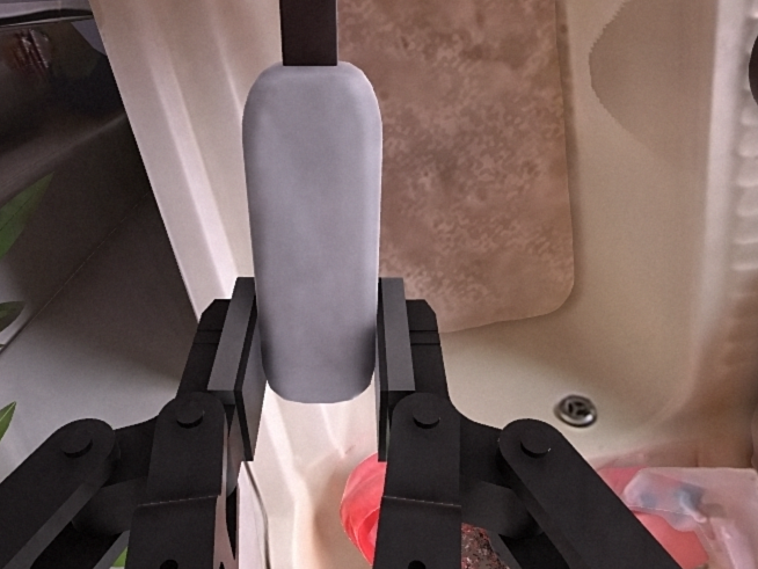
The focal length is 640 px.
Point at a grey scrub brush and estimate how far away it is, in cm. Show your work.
Position in the image: (313, 235)
Edge pixels: (243, 109), (378, 109)
Span in the image = 378 − 243 = 135 px
Actual span ≈ 2.5 cm
Distance = focal length × actual span ÷ span in the image = 640 × 2.5 ÷ 135 = 11.9 cm
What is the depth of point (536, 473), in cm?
10.4
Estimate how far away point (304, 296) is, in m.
0.131
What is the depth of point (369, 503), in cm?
43.9
